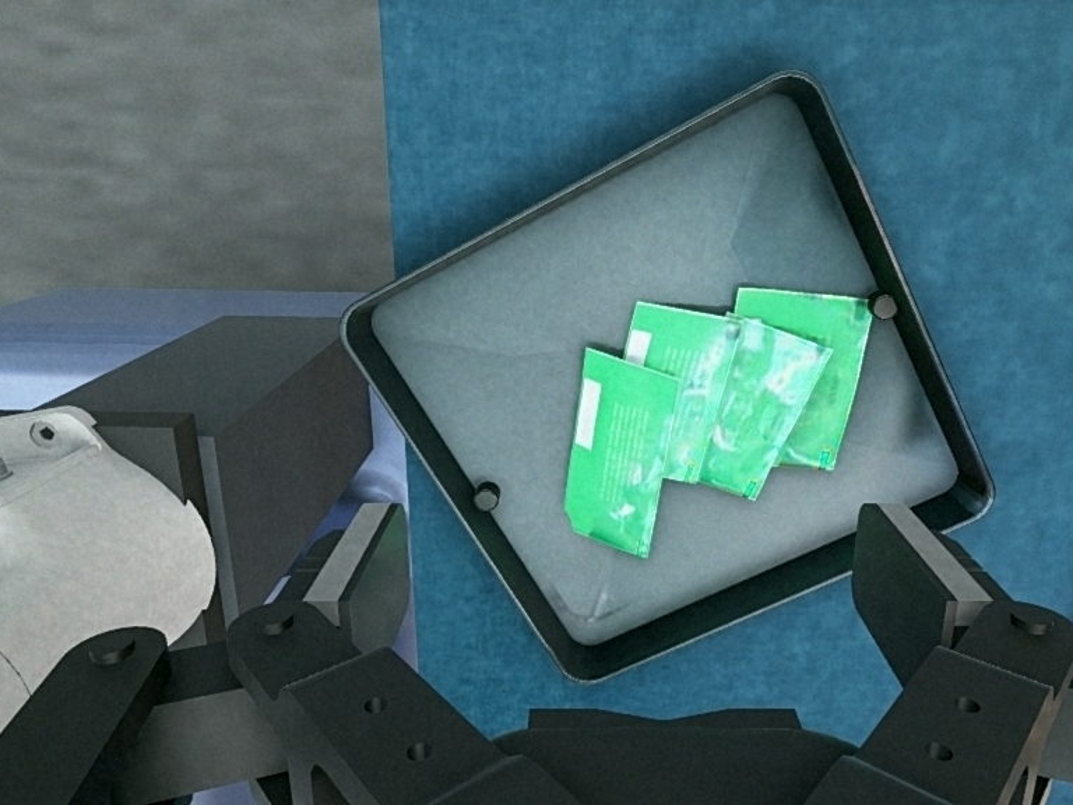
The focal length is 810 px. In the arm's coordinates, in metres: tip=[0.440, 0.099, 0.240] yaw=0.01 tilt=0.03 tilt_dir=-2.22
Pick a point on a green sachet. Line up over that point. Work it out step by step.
Green sachet: at (632, 403)
Spot straight below the gripper: (608, 276)
Error right in the picture ≈ 0.014 m
Error up in the picture ≈ -0.070 m
Picture right, in the arm's axes = (cos(yaw), sin(yaw)) = (cos(0.01), sin(0.01)) = (1.000, 0.010)
Picture up, in the arm's axes = (-sin(yaw), cos(yaw)) = (-0.010, 1.000)
Move = error right · picture right + error up · picture up = 0.014 · (1.000, 0.010) + (-0.070) · (-0.010, 1.000) = (0.015, -0.070) m
Goal = tip + move = (0.440, 0.099) + (0.015, -0.070) = (0.455, 0.029) m
Length of the move = √(0.015² + (-0.070)²) = 0.072 m
Lined up before moving (within 0.02 m)? 0.072 ≥ 0.02, so no
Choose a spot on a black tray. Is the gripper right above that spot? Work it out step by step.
Black tray: at (679, 208)
Spot straight below the gripper: (608, 276)
Error right in the picture ≈ 0.038 m
Error up in the picture ≈ 0.037 m
Picture right, in the arm's axes = (cos(yaw), sin(yaw)) = (cos(0.01), sin(0.01)) = (1.000, 0.010)
Picture up, in the arm's axes = (-sin(yaw), cos(yaw)) = (-0.010, 1.000)
Move = error right · picture right + error up · picture up = 0.038 · (1.000, 0.010) + 0.037 · (-0.010, 1.000) = (0.038, 0.037) m
Goal = tip + move = (0.440, 0.099) + (0.038, 0.037) = (0.478, 0.136) m
Length of the move = √(0.038² + 0.037²) = 0.053 m
Lined up (within 0.02 m)? 0.053 ≥ 0.02, so no
